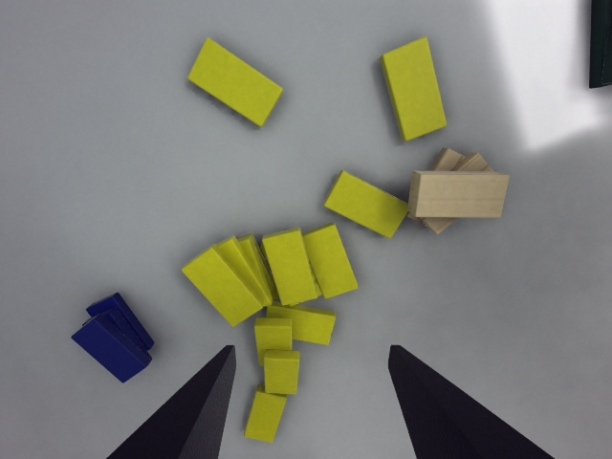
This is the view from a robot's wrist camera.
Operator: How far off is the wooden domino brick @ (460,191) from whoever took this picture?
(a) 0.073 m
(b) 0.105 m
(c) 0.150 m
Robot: c
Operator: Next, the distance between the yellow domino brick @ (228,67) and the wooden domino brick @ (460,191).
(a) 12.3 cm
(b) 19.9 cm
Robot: a
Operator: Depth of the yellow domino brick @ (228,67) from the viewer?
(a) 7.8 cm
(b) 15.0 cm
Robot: b
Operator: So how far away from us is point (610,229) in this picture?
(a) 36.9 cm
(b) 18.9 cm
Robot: b
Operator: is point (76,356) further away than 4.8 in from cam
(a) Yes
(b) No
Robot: a
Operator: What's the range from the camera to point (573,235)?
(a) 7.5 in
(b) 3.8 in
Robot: a
